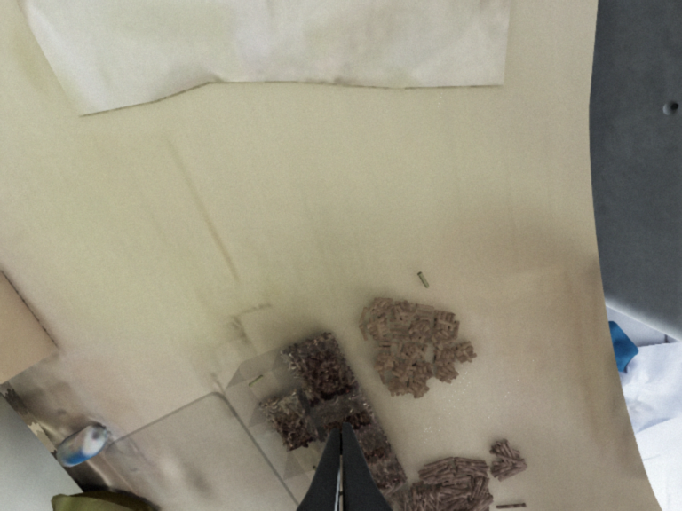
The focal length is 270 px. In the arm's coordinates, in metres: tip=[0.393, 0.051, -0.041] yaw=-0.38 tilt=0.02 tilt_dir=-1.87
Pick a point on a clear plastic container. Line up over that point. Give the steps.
Clear plastic container: pixel (229, 444)
Going straight down, the gripper lands at: (341, 367)
Error right in the picture ≈ -0.060 m
Error up in the picture ≈ -0.038 m
Picture right, in the arm's axes = (cos(yaw), sin(yaw)) = (cos(-0.38), sin(-0.38)) = (0.929, -0.371)
Picture up, in the arm's axes = (-sin(yaw), cos(yaw)) = (0.371, 0.929)
Move = error right · picture right + error up · picture up = -0.060 · (0.929, -0.371) + (-0.038) · (0.371, 0.929) = (-0.070, -0.013) m
Goal = tip + move = (0.393, 0.051) + (-0.070, -0.013) = (0.323, 0.038) m
Length of the move = √((-0.070)² + (-0.013)²) = 0.071 m
Already lined up (within 0.02 m)? 0.071 ≥ 0.02, so no
